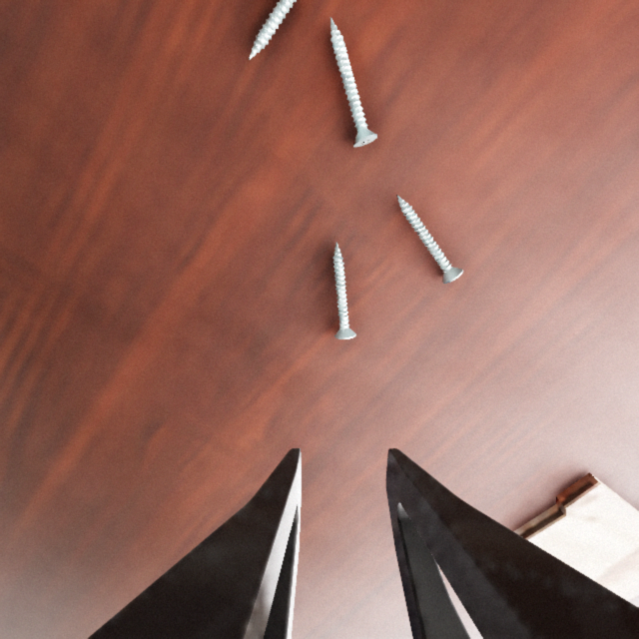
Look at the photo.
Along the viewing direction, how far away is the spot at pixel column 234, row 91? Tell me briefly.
Roughly 0.105 m from the viewpoint.
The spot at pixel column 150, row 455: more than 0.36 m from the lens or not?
No
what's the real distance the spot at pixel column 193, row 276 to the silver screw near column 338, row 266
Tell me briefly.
approx 0.053 m
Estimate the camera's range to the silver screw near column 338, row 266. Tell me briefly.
0.118 m.
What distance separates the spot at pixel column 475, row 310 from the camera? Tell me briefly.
It's about 0.126 m away.
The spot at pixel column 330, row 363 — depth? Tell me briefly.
Approximately 0.134 m.
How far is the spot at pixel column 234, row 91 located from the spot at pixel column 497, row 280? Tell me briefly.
Straight line: 0.109 m.
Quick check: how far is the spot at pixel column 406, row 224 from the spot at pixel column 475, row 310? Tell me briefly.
It comes to 0.042 m.
